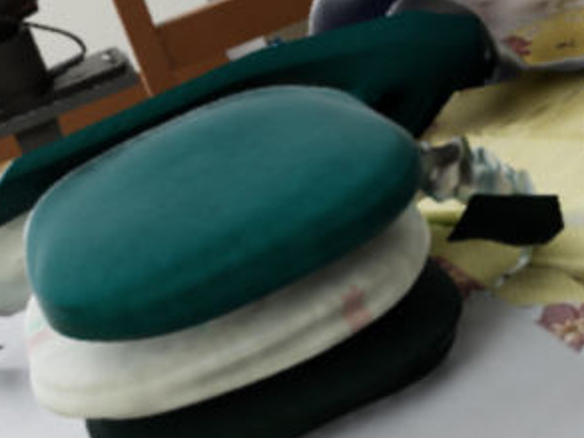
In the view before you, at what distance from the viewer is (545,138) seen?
1188 mm

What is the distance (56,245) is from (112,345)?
0.198 feet

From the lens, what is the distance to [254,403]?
3.005 ft

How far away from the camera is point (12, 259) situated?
1.08m

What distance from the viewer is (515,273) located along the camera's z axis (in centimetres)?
102.3

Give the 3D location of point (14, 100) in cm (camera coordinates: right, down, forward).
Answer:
(-25.2, -10.8, 161.2)

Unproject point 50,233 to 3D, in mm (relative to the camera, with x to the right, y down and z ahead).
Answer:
(-130, 8, 951)

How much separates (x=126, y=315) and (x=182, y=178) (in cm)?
11.9

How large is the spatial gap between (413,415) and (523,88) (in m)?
0.43

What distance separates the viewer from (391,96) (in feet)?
3.52

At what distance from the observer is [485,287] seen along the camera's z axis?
40.17 inches

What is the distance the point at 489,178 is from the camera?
3.549 ft

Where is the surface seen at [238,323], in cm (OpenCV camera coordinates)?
(-2.8, 5.4, 89.7)

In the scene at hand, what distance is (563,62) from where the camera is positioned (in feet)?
4.20

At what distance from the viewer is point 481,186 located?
1079mm
